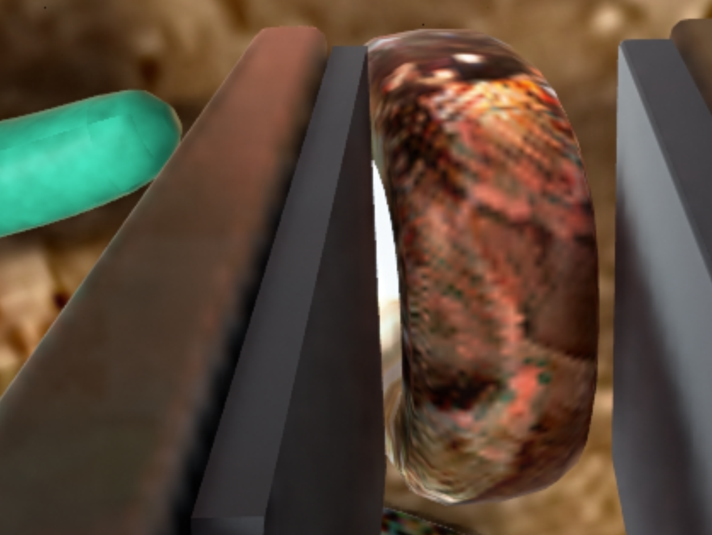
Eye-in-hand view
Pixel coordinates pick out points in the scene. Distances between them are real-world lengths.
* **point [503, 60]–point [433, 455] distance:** 1.0 inches
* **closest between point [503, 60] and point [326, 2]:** Point [503, 60]
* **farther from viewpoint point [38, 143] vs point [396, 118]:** Point [38, 143]
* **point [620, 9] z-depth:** 4.8 inches
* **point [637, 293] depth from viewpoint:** 3.1 inches
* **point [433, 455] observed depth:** 3.6 inches
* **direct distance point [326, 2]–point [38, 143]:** 1.0 inches
